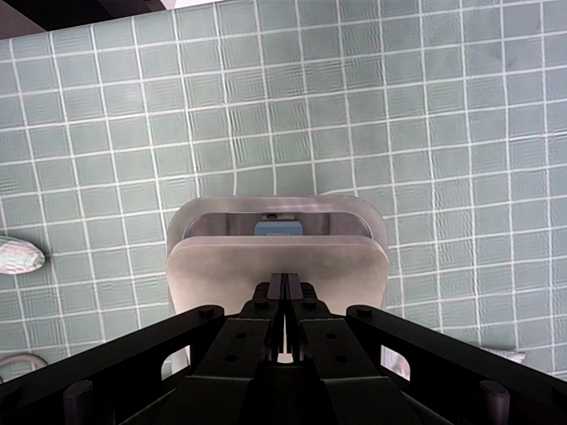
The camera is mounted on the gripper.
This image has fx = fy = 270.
> Need depth of point [67, 283] from the camera.
0.337 m
> What's the depth to point [457, 51]?
0.324 m
> Please tell me the depth of point [201, 130] as seen from the camera.
0.326 m
> In this image, is point [431, 91] over 0.6 m away from the camera? (yes/no)
no
